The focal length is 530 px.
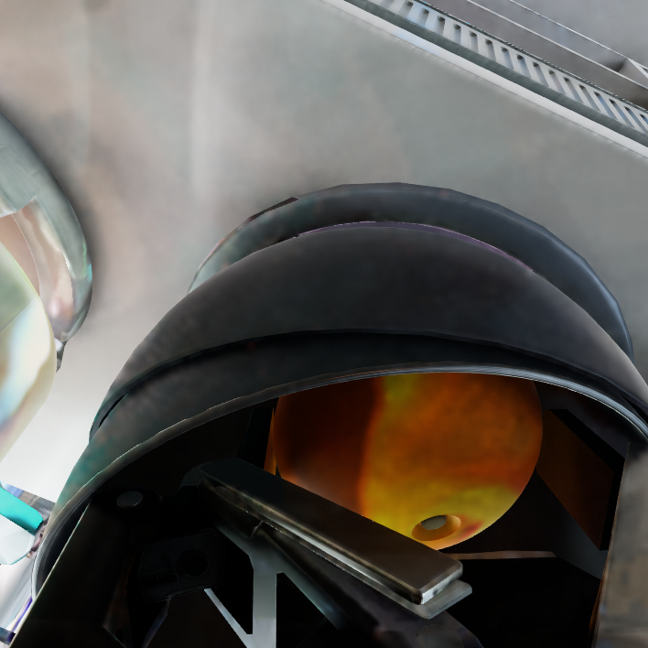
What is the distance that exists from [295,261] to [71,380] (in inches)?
6.40

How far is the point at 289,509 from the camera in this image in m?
0.086

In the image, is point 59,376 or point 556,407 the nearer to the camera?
point 556,407

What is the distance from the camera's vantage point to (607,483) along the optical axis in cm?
12.4

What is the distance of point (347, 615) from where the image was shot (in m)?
0.073

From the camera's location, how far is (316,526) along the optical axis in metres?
0.080

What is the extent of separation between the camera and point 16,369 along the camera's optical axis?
0.509ft

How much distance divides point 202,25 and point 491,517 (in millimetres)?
148

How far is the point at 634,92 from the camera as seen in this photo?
0.356 meters

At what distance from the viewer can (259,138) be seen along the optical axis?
0.152 m

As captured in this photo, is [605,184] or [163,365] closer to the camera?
[163,365]

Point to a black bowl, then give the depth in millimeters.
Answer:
(454, 288), 110 millimeters

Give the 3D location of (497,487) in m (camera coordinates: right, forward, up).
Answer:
(0.043, 0.131, -0.041)

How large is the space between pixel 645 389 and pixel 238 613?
0.100 metres

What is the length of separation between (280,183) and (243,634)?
117mm

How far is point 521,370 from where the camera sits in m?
0.100

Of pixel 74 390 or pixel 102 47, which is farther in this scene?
pixel 74 390

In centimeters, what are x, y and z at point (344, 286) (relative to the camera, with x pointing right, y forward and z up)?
(0.4, 11.0, 0.8)
